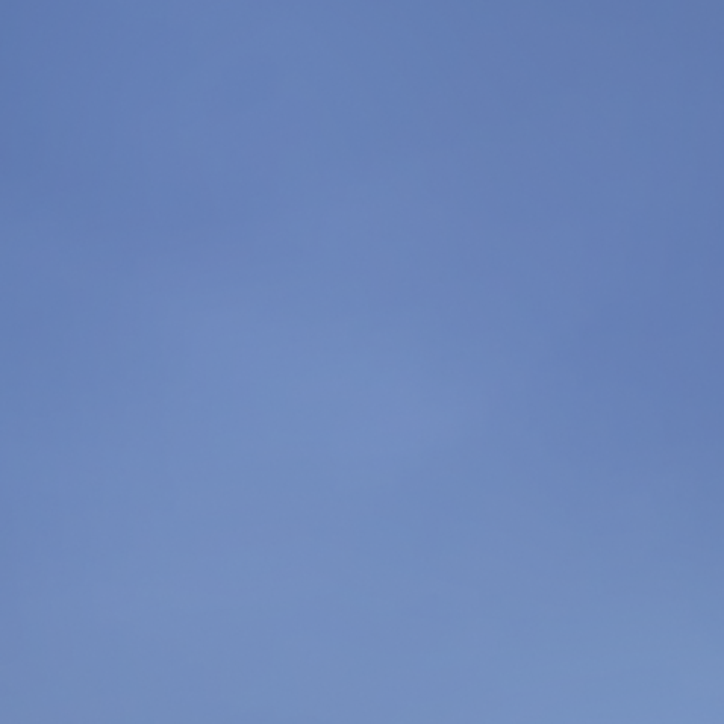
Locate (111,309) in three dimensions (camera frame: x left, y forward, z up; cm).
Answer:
(5.6, 59.5, 1.2)

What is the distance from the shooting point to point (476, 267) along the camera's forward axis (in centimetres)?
61.0

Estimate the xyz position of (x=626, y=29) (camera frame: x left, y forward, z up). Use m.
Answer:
(-0.058, 0.588, 0.073)

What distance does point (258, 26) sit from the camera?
567mm

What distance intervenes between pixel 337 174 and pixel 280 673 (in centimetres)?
13.8

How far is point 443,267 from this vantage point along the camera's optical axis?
608 mm

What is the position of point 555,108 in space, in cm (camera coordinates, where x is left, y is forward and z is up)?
(-4.3, 59.4, 5.7)

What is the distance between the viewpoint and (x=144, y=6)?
1.834 ft

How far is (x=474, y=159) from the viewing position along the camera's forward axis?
596mm

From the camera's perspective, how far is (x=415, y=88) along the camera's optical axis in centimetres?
58.3

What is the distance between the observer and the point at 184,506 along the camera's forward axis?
62.6 centimetres

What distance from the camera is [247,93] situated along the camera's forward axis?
22.63 inches

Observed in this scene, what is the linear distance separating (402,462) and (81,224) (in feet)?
0.339

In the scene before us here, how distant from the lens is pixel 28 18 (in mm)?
554

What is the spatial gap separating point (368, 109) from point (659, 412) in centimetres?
11.4
